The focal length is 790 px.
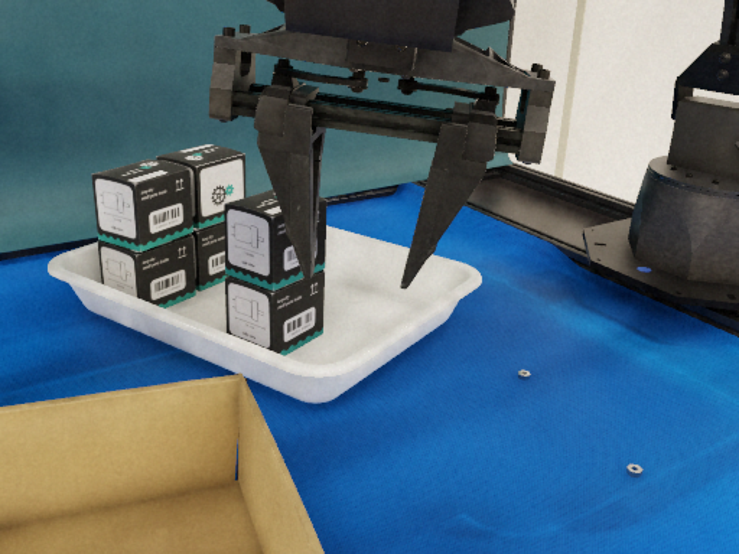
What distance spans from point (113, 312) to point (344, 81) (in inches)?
13.18

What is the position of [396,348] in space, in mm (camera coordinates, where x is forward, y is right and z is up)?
(567, 19, -52)

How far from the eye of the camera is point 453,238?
0.832 metres

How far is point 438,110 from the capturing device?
1.240 feet

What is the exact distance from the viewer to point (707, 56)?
0.626 meters

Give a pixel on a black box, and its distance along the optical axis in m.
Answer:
(142, 199), 0.590 m

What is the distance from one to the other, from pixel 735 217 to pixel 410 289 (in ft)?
0.860

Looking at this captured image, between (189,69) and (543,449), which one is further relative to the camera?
(189,69)

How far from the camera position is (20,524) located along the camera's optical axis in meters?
0.403

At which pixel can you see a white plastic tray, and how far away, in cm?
(384, 325), 62.8 cm

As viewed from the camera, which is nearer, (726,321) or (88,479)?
(88,479)

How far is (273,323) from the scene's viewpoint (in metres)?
0.555

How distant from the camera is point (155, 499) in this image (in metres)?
0.425

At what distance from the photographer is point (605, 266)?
0.656m

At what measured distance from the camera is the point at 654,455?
48.5cm

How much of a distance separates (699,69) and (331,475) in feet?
1.453

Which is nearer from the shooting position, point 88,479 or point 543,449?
point 88,479

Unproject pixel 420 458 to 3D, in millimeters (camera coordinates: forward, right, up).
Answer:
(473, 31, -109)

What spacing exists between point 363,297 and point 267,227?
166 millimetres
